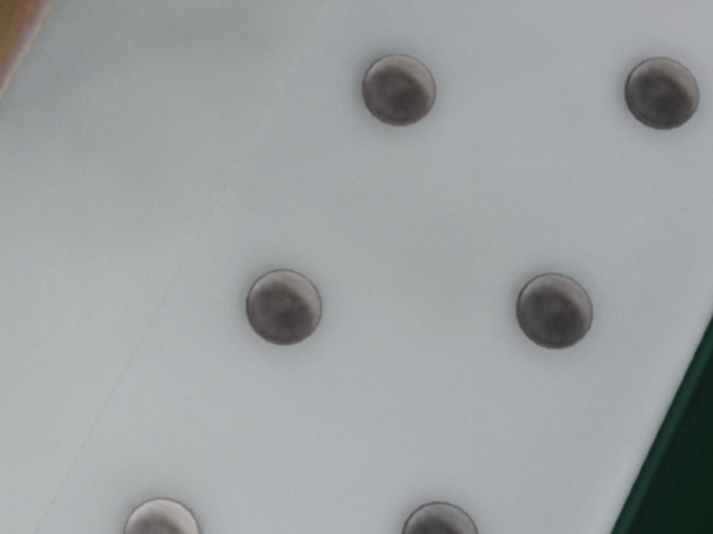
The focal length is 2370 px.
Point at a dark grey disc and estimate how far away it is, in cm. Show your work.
Position in the image: (662, 87)
Edge pixels: (629, 72), (692, 114)
Size in the image = √((692 − 629)² + (114 − 72)²) = 76 px
Actual size ≈ 1.5 cm
Depth = focal length × actual size ÷ size in the image = 2370 × 1.5 ÷ 76 = 46.8 cm
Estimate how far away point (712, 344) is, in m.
0.488
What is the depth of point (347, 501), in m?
0.469
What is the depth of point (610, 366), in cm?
47.7
